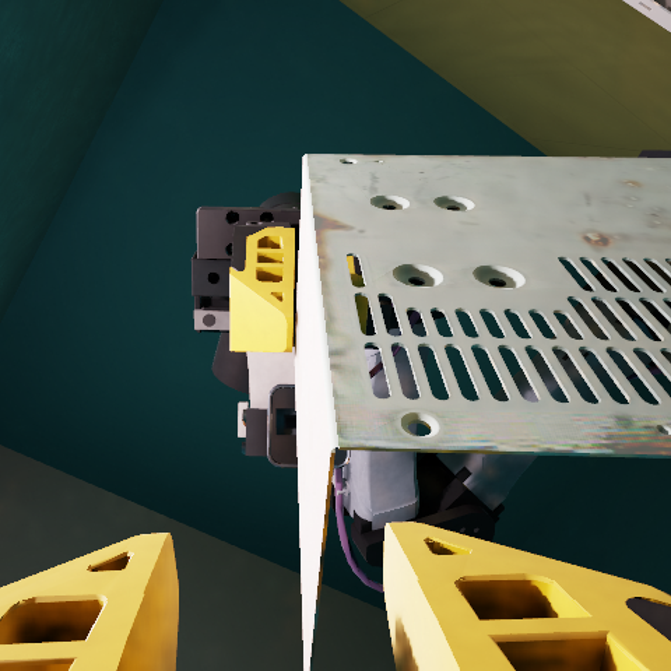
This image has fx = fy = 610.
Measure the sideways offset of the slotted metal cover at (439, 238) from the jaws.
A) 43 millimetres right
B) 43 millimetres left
A
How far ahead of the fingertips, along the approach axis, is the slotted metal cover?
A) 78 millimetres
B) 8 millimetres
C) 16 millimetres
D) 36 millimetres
A
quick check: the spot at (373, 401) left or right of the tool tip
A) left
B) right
B
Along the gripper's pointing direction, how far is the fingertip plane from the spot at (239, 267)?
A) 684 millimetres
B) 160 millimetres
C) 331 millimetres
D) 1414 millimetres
B
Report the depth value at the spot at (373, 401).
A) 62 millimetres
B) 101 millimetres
B
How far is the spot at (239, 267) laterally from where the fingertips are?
10 millimetres left
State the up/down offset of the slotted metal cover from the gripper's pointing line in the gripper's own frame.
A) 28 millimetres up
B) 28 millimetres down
A
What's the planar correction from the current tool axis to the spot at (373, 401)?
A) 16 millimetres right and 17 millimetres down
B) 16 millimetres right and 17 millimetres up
B
